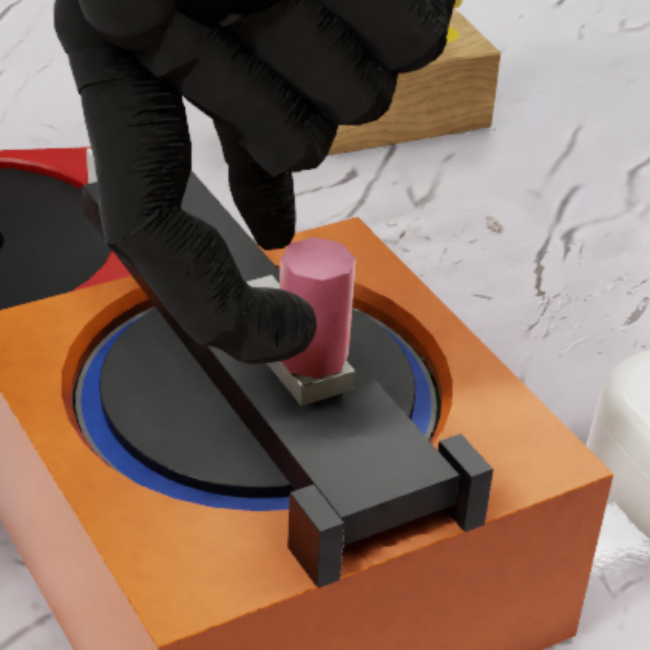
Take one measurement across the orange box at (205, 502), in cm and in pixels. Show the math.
Actual span ≈ 17.0 cm
Edges: (43, 594), (486, 345)
Span in pixels = √((486 - 43)² + (594 - 345)²) = 508 px
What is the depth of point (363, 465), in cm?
43.5
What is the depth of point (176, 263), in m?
0.376
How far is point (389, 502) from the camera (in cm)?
42.5
